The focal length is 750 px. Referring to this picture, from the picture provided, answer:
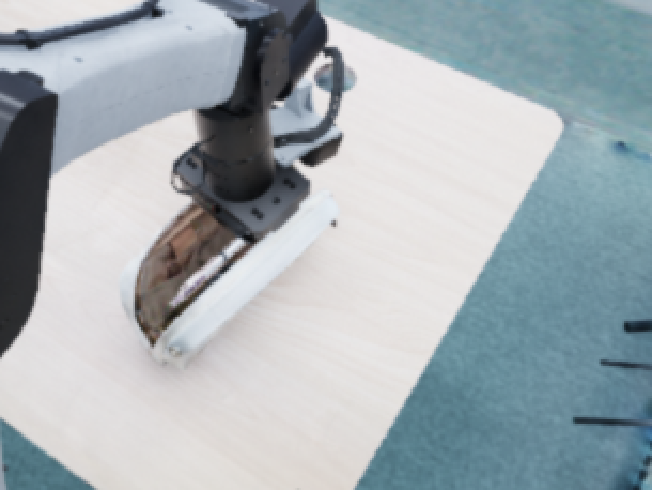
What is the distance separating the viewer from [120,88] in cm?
34.9

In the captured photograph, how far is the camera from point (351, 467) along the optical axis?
643 mm

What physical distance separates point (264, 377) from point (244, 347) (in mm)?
34

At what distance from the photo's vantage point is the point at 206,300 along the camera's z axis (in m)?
0.595

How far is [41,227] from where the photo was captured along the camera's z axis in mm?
303

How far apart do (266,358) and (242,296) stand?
9.8cm

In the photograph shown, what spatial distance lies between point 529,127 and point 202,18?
53.4cm

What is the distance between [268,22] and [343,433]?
14.34 inches

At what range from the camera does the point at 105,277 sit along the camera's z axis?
2.374 ft

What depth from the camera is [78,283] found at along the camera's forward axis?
28.26 inches

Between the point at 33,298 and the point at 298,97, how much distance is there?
0.364 meters

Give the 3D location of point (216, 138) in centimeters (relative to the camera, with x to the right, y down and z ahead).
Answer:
(-7.8, -7.6, 52.7)

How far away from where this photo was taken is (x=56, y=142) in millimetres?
306

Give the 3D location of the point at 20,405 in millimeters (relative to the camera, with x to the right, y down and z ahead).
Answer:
(-273, 143, 650)

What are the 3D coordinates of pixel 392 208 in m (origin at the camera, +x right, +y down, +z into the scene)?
(0.066, -0.037, 0.788)

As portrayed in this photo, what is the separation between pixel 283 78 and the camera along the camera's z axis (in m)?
0.499

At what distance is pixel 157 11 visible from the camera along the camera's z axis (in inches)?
15.03
